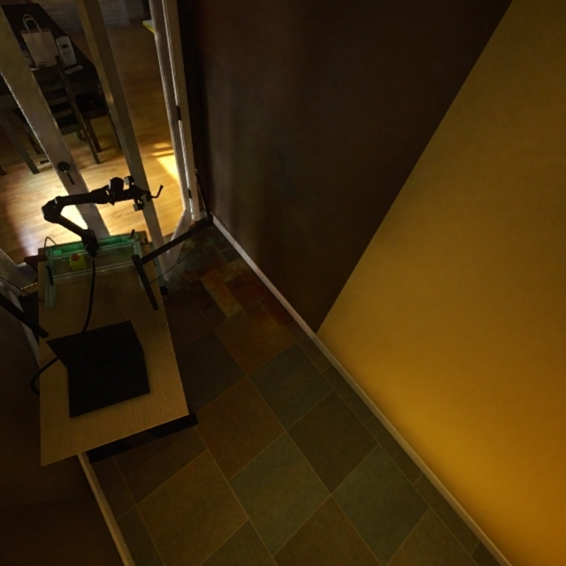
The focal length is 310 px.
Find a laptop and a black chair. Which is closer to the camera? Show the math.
Laptop: at (110, 368), depth ≈ 152.1 cm
Black chair: at (72, 119), depth ≈ 291.7 cm
Compare the depths: 152.1 < 291.7
Closer: laptop
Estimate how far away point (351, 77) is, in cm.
120.3
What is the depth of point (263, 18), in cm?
140.8
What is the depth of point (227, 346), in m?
2.456
